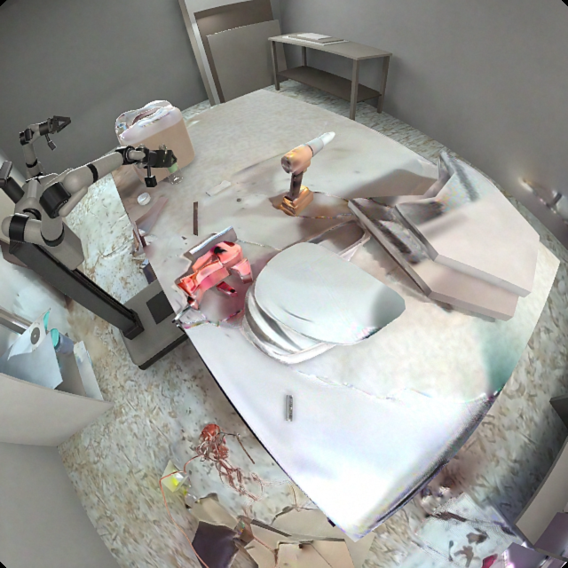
From where this photo was taken, how far away is the orange cordless drill at <294, 161> (inches)? Leave out the unit.

28.3

how far away is the white curved shell at <302, 289> from the orange cordless drill at <294, 161>
(in inches) Leave out the unit.

14.3

distance from pixel <38, 422> to pixel <358, 242> (inches)? Leave out the unit.

80.5

Range to the white curved shell at <302, 289> (inches)? Leave out the unit.

27.2

In this picture, how far from the camera is pixel <161, 159> (inches)? Leave out the unit.

33.8

Depth estimate for pixel <65, 338>, please. (in inches) Leave out the unit.

54.8

